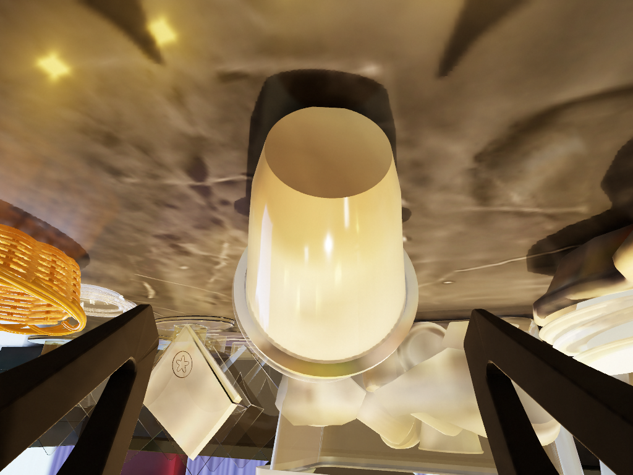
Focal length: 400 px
| remaining fingertip advance to the orange woven basket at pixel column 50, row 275 | 130 mm |
| the spot at pixel column 208, row 151 distance (gripper tips) | 105 mm |
| forward gap from the fingertips along the approach axis to the spot at pixel column 476, row 297 | 204 mm |
| the orange woven basket lateral displacement from the fingertips | 174 mm left |
| L/R offset from the fingertips to the spot at pixel column 232, row 253 | 60 mm left |
| end effector to the spot at pixel column 232, row 253 axial | 162 mm |
